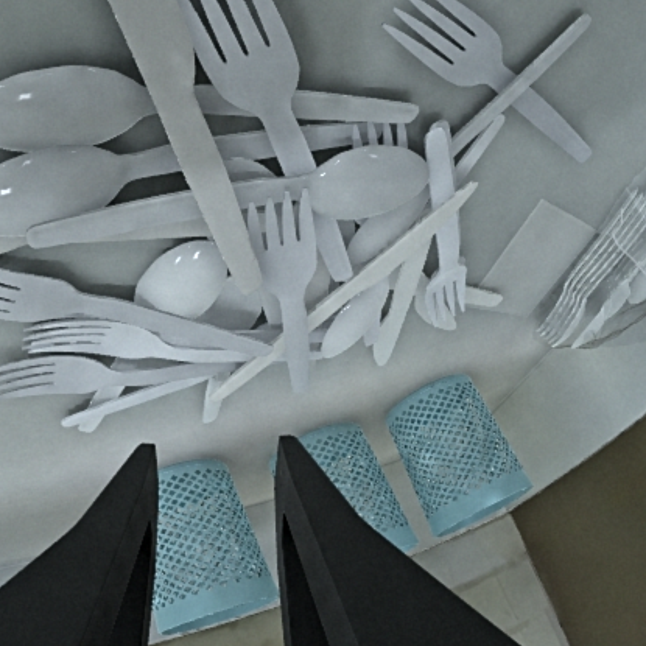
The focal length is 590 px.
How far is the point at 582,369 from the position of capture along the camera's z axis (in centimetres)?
52.3

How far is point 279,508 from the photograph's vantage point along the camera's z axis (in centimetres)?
10.5

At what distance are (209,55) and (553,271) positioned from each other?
0.31 meters

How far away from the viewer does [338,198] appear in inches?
8.22

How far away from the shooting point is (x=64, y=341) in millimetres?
226

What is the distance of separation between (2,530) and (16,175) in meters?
0.35

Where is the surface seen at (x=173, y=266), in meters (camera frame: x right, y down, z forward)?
(-0.056, -0.021, 0.217)

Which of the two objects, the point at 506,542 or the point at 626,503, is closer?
the point at 626,503

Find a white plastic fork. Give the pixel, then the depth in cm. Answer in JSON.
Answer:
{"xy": [122, 343], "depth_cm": 24.2}

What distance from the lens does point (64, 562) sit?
2.50 inches

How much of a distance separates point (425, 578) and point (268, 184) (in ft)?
0.52

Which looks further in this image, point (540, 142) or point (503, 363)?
point (503, 363)

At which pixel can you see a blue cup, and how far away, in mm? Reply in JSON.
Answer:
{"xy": [238, 600], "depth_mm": 350}

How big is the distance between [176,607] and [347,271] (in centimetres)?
25.1

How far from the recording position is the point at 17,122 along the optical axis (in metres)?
0.14

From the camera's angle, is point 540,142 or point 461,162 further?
point 540,142

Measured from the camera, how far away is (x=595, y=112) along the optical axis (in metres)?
0.26

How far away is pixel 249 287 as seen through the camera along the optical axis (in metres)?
0.22

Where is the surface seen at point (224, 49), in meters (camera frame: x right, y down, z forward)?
(-0.025, -0.075, 0.148)
